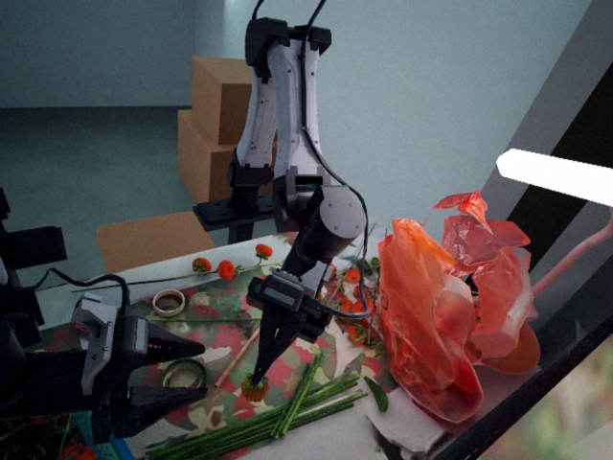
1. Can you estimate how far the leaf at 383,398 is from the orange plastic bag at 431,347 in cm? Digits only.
10.7
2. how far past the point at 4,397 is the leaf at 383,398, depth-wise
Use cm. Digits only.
23.3
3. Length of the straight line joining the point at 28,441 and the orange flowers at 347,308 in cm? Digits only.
44.8
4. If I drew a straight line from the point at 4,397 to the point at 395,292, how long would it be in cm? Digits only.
46.9
